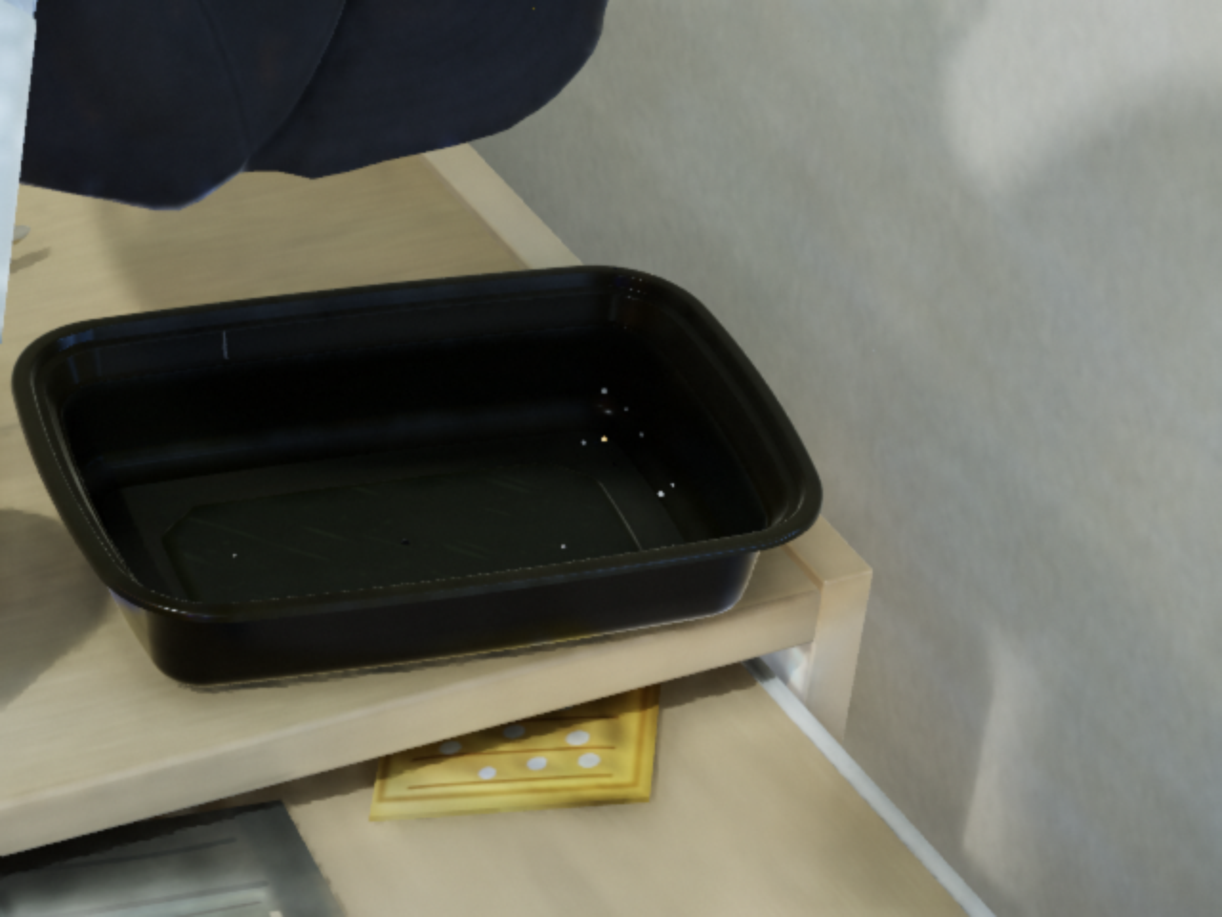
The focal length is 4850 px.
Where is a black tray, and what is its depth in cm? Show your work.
Position in the image: (583, 449)
Endpoints: (59, 514), (792, 422)
Span in pixels = sqrt((792 - 59)^2 + (514 - 422)^2) = 739 px
Physical span: about 22.6 cm
Depth = focal length * physical span / span in pixels = 4850 * 22.6 / 739 = 148.3 cm
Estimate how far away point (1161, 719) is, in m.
1.501
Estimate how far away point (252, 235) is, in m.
1.583
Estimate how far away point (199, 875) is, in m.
1.366
